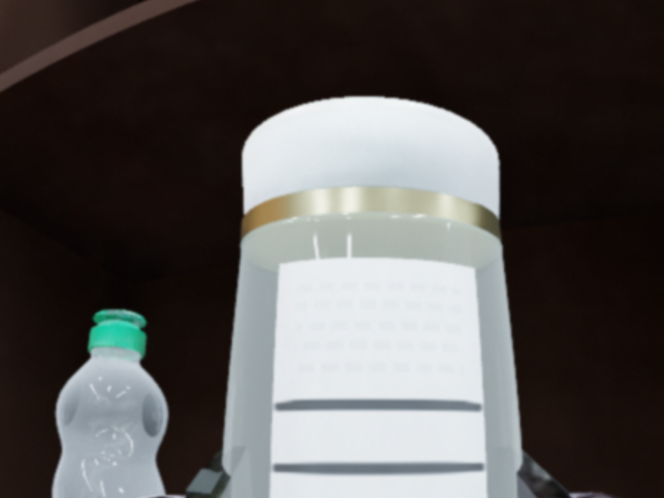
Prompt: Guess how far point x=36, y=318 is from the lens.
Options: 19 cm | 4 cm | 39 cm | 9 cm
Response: 39 cm

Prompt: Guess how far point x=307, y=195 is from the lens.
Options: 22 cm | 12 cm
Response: 12 cm

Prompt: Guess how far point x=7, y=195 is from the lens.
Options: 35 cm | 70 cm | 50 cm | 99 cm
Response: 35 cm

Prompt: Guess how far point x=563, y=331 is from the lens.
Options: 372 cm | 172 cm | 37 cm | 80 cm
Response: 37 cm

